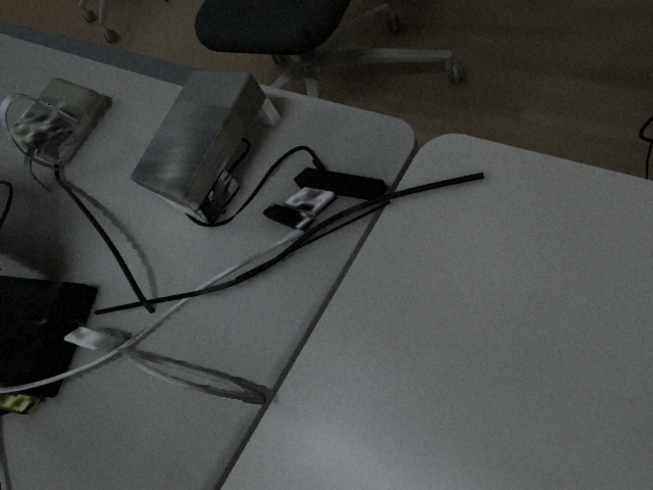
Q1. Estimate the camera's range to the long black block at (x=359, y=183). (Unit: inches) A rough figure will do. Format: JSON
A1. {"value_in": 16}

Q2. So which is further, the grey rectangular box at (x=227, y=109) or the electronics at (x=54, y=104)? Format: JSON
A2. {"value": "electronics"}

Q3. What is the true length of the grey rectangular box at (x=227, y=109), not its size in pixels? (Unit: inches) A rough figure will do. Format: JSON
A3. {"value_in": 6}

